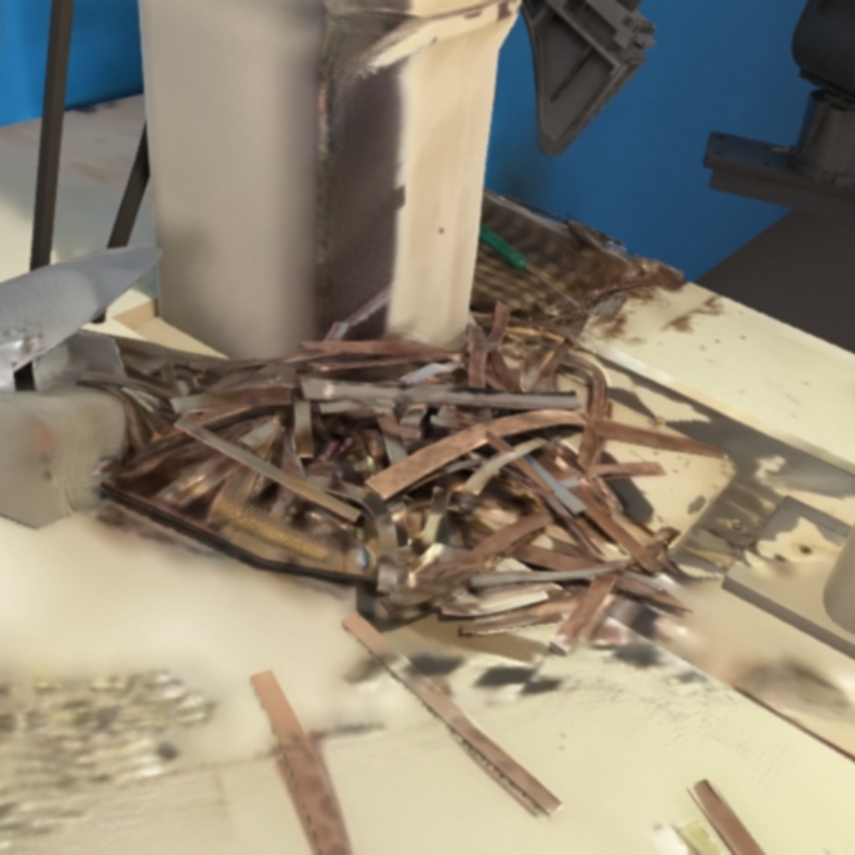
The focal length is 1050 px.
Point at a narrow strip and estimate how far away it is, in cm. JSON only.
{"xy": [356, 624], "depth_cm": 40.7}
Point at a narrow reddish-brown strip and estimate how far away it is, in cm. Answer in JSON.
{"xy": [337, 839], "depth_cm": 33.5}
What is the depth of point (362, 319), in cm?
50.1
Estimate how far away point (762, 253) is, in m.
2.555
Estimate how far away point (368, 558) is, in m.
0.427
